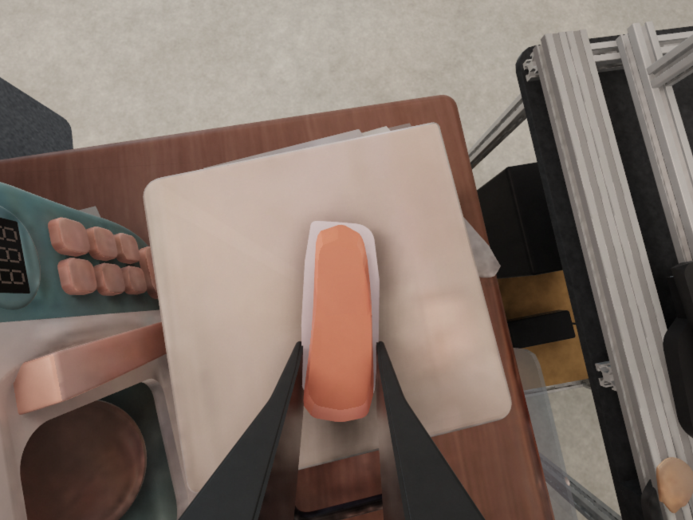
i need the depth for the point at <82, 230>
(in cm) Just the number.
Answer: 17.3
The point at <672, 45> further away than the point at <30, 326>?
Answer: yes
Now determine: the point at <19, 321> or the point at <402, 418>, which is farther from the camera?
Answer: point at <19, 321>
Depth to the point at <80, 402>, please. (in cm) Just the number.
Answer: 15.4
